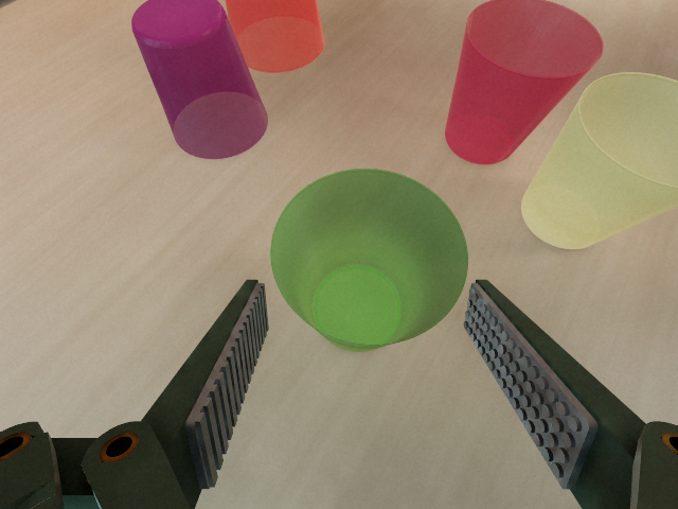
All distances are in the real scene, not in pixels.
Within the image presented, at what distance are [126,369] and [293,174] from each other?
16.6 cm

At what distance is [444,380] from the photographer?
0.184 meters

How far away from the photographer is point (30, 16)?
13.25 inches

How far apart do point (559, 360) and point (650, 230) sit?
21.7cm

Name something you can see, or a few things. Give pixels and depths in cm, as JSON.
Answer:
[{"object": "purple plastic cup", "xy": [197, 34], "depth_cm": 18.7}, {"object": "red plastic cup", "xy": [497, 111], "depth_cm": 20.2}, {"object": "yellow plastic cup", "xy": [628, 174], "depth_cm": 14.8}, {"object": "green plastic cup", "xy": [394, 255], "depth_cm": 18.9}]

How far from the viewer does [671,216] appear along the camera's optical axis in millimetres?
233

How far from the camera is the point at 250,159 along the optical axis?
25.4cm

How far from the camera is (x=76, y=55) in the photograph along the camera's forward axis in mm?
309

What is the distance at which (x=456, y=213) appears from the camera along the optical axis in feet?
0.765

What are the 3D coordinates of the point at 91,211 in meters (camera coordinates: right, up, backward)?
(-0.177, 0.031, -0.232)

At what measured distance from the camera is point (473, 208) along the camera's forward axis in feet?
0.771

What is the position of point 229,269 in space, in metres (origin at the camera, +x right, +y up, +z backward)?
(-0.072, -0.010, -0.213)

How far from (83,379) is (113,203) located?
121 mm

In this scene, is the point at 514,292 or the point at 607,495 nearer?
the point at 607,495

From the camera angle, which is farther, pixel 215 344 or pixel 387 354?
pixel 387 354

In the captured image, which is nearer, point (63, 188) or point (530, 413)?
point (530, 413)

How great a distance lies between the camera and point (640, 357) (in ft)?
0.623

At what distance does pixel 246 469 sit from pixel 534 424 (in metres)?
0.141
